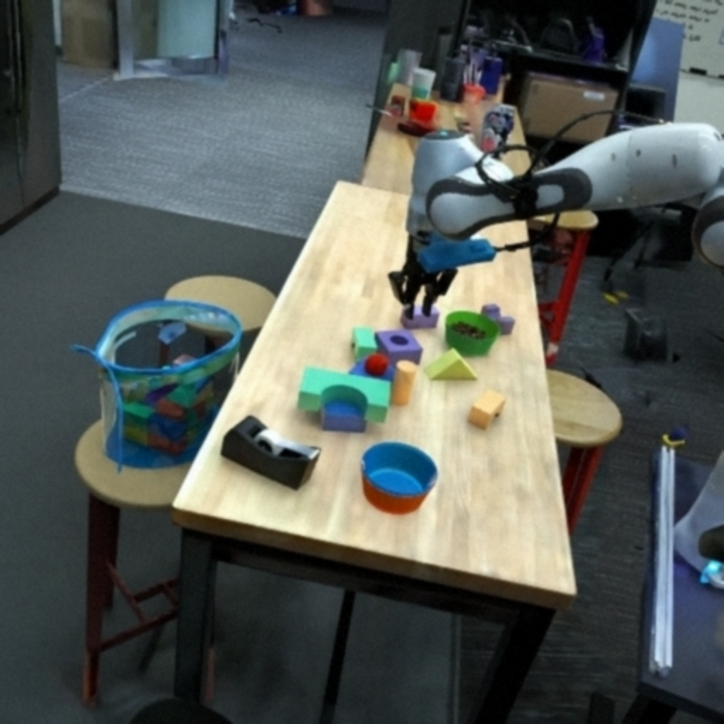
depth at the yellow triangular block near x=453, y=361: 1.5 metres
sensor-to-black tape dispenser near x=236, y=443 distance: 1.2 metres
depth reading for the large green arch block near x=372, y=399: 1.3 metres
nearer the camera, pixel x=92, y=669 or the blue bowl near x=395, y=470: The blue bowl near x=395, y=470
